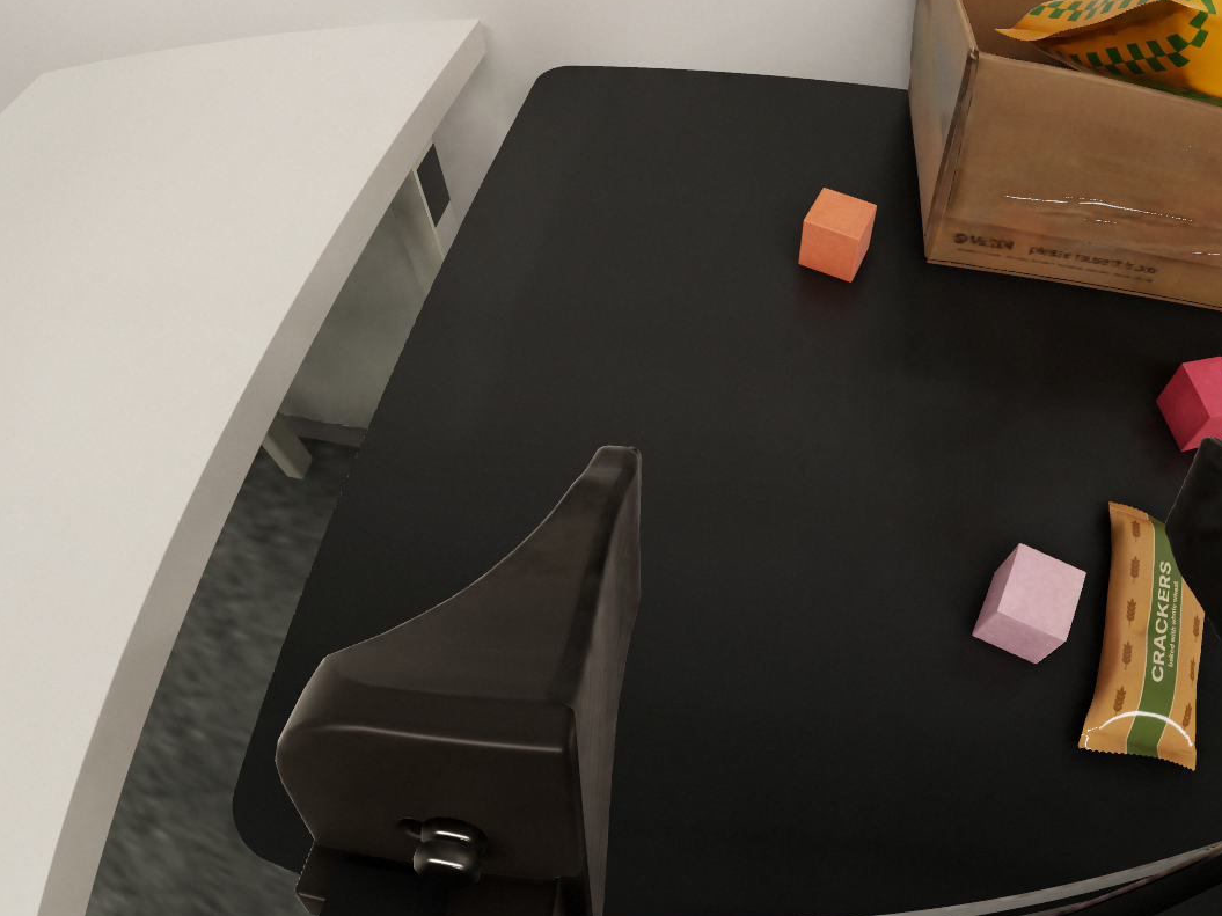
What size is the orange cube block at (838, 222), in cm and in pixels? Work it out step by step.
Actual span ≈ 4.8 cm
Edges: (823, 272), (848, 195)
Span in pixels = sqrt((848 - 823)^2 + (272 - 195)^2) = 81 px
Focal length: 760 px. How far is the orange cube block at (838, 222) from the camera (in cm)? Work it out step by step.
Distance = focal length * actual span / span in pixels = 760 * 4.8 / 81 = 45.0 cm
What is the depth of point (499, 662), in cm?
5.5
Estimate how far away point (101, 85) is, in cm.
61.7
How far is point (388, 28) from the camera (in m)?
0.59
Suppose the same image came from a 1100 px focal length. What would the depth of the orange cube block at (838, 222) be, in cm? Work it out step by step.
Distance = focal length * actual span / span in pixels = 1100 * 4.8 / 81 = 65.2 cm
